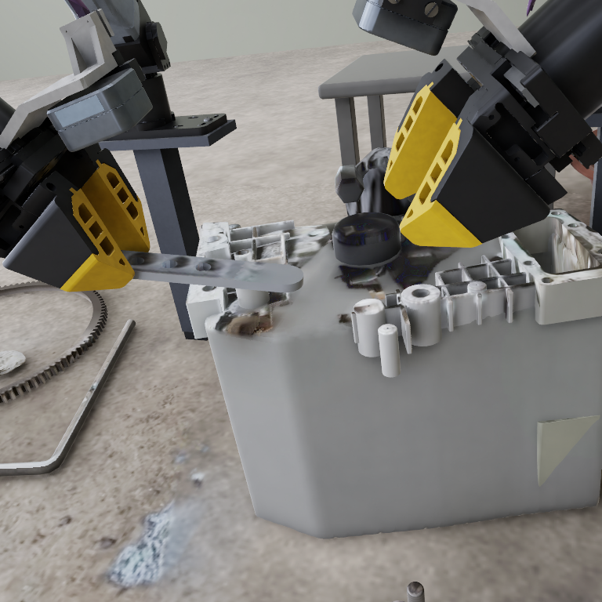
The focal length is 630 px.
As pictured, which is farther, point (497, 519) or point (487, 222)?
point (497, 519)

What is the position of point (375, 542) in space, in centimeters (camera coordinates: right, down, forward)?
(7.0, 22.6, 58.7)

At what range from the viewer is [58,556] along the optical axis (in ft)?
2.05

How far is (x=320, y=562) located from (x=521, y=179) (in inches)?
16.53

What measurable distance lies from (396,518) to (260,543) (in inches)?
5.25

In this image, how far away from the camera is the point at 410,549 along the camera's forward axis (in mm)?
575

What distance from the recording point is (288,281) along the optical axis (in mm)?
384

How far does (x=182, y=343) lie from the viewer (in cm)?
95.6

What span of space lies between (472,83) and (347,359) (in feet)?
0.77

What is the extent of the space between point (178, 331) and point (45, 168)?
25.66 inches

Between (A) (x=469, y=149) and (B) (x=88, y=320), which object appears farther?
(B) (x=88, y=320)

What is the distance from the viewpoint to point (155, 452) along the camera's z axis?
2.438ft

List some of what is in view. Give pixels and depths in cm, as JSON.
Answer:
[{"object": "grey holed bar", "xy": [149, 263], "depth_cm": 39.7}]

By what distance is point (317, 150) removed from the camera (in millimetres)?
1804

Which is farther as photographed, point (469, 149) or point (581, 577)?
point (581, 577)

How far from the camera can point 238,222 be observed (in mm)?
1380

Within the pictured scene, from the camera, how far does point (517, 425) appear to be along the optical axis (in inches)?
21.27

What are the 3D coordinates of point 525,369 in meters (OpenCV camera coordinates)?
(0.185, 0.056, 0.515)
